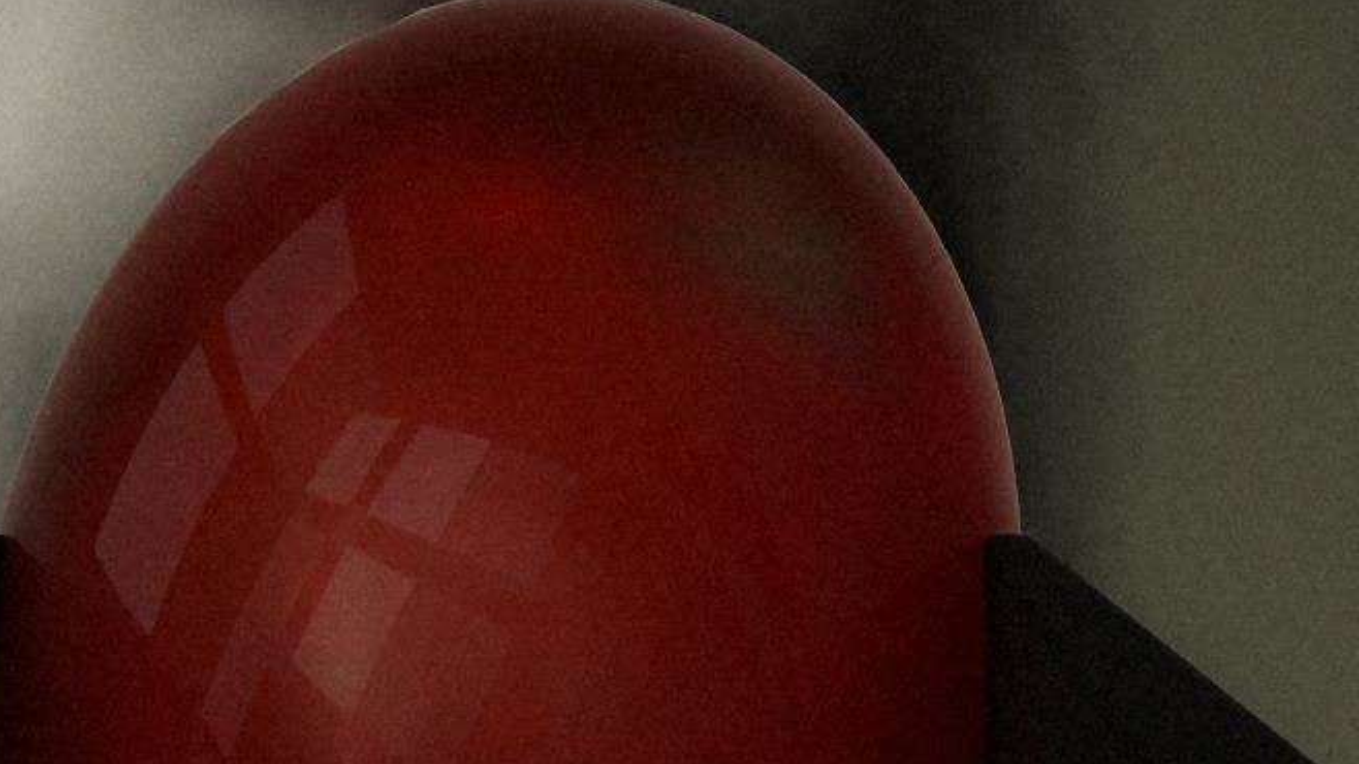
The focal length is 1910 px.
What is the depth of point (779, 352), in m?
0.095
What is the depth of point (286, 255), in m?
0.097
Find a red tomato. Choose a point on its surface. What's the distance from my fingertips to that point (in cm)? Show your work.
Where the fingertips would meet: at (496, 620), depth: about 10.7 cm
Red tomato: at (637, 678), depth: about 9.0 cm
Ahead = object depth - fingertip depth = 9.0 - 10.7 = -1.7 cm
Right of the fingertips: about 0.7 cm
Down from the fingertips: about 0.1 cm
Straight-line distance = sqrt(ahead^2 + right^2 + down^2) = sqrt((-1.7)^2 + 0.7^2 + 0.1^2) = 1.8 cm
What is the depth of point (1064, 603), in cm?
9.1
